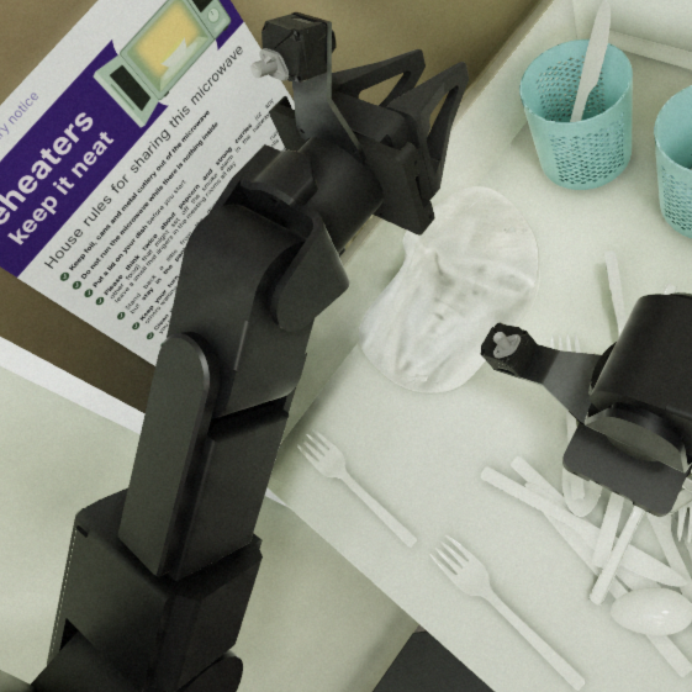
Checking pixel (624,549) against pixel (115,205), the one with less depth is pixel (115,205).
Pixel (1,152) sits three hundred seventy-nine millimetres from the camera.
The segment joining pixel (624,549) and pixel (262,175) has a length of three hundred eighty-two millimetres.
